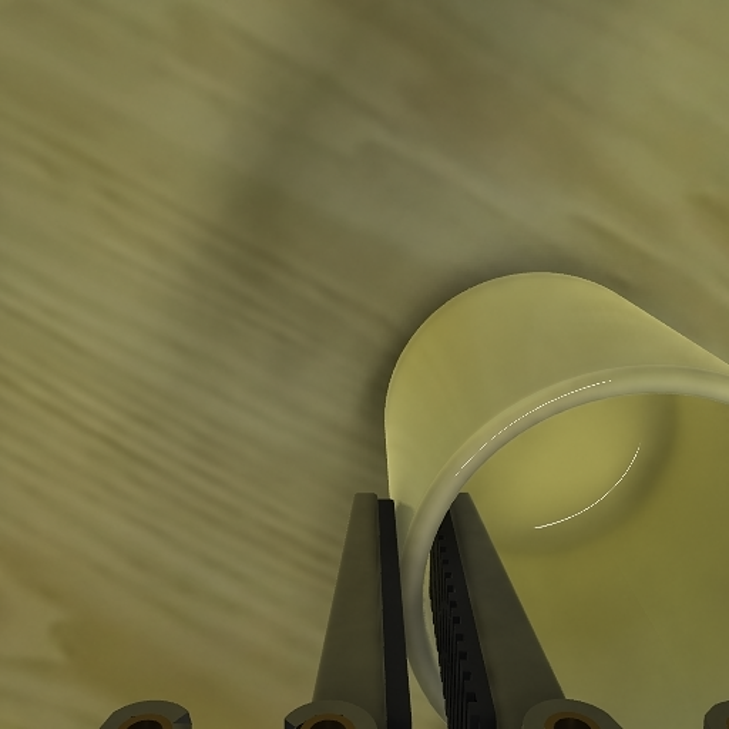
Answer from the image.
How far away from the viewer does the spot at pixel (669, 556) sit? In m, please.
0.200 metres

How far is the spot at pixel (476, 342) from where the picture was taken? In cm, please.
17.3 centimetres

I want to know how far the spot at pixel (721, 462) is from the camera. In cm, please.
19.0 centimetres

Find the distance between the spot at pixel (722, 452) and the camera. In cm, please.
18.8 centimetres

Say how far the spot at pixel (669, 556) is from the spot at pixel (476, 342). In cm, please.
7.6 centimetres

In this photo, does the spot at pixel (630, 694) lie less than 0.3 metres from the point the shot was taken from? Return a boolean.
True

